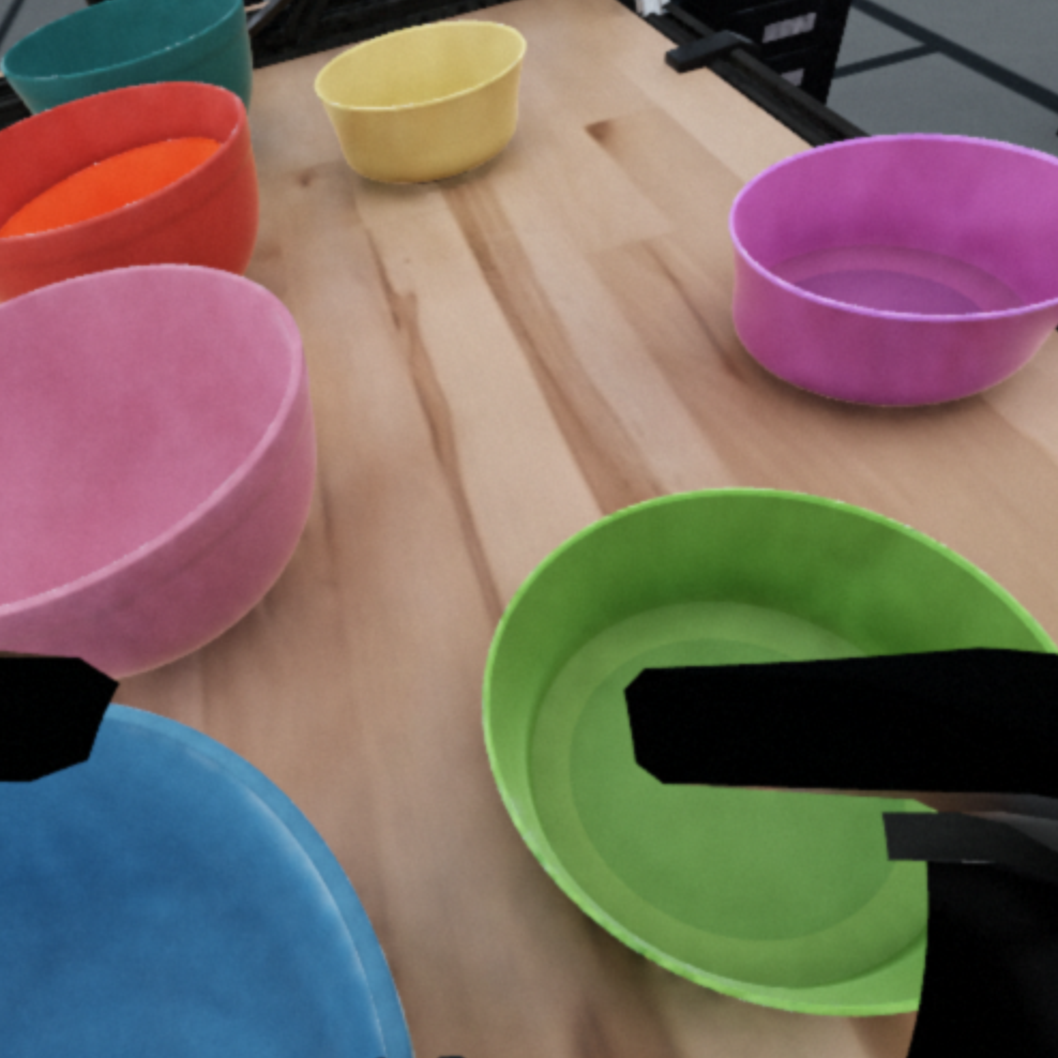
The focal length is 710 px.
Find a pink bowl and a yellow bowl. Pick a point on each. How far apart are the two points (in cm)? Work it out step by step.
Pink bowl: at (183, 478), depth ≈ 27.2 cm
Yellow bowl: at (412, 84), depth ≈ 43.9 cm
Gap in the image plane ≈ 28.7 cm
Depth gap = 43.9 - 27.2 = 16.7 cm
Total distance = √(gap in the image plane² + depth gap²) = √(28.7² + 16.7²) = 33.2 cm
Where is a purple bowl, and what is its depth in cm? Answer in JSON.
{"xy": [851, 232], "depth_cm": 29.1}
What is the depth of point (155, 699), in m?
0.226
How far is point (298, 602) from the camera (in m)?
0.240
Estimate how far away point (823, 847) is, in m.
0.168
